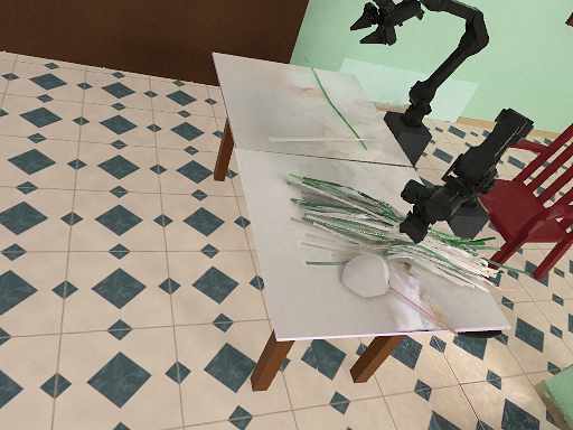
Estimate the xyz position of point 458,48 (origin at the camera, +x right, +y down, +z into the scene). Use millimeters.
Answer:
(589, -570, 1590)

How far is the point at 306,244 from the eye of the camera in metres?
1.122

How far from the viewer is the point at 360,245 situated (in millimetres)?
1172

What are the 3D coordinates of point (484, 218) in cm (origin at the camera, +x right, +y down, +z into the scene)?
(62.0, 1.2, 145.5)

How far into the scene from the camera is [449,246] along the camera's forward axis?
125.6cm

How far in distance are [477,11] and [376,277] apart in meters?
0.967

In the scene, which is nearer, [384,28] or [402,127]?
[384,28]

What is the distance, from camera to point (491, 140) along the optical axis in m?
1.030

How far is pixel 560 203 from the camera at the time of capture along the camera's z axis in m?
2.045

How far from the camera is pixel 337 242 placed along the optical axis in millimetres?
1157

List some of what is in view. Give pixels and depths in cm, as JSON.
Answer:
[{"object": "rounded whitish blob", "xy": [363, 279], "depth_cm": 106.7}, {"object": "red armchair", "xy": [507, 214], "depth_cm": 196.1}]

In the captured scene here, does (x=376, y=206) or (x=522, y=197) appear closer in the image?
(x=376, y=206)

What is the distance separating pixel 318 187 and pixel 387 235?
232 mm

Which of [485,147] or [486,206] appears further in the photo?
[486,206]

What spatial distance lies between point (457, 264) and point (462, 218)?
0.259 m

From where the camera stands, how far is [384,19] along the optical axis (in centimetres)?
141.7

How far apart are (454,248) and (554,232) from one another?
977mm

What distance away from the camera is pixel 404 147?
1.756 meters
